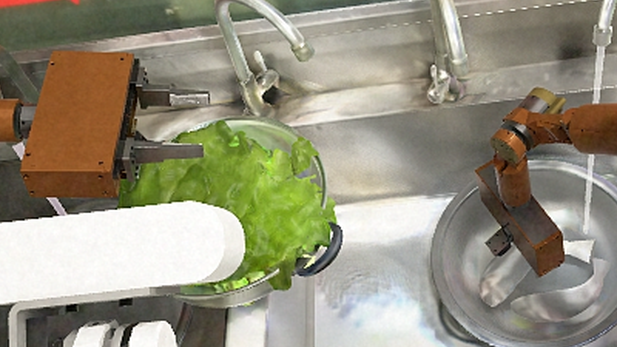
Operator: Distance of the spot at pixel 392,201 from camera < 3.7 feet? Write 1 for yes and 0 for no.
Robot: 0
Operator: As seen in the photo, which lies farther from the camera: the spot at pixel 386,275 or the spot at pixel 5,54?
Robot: the spot at pixel 386,275
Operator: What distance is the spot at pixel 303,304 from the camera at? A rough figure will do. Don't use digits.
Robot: five feet
